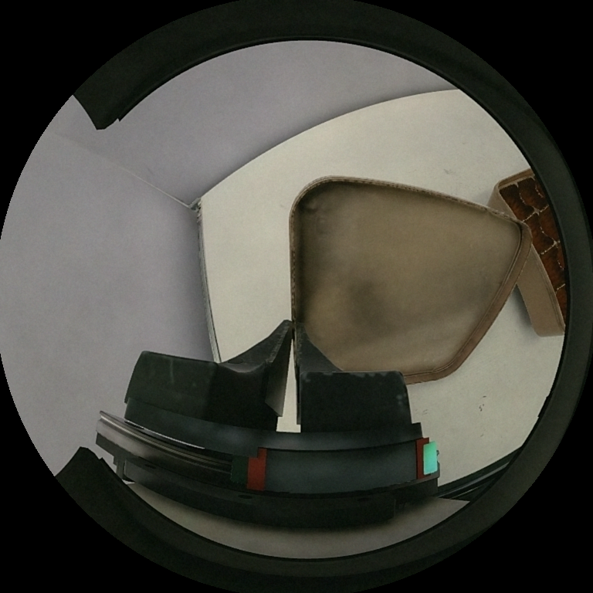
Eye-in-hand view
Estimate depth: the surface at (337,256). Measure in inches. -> The depth is 4.6 in.
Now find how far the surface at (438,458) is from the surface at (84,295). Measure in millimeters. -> approx 541 mm
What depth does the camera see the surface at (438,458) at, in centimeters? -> 17.1 cm, roughly.
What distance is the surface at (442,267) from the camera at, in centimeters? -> 11.6 cm.
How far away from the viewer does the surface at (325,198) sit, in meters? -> Looks like 0.098 m.
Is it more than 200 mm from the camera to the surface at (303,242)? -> No
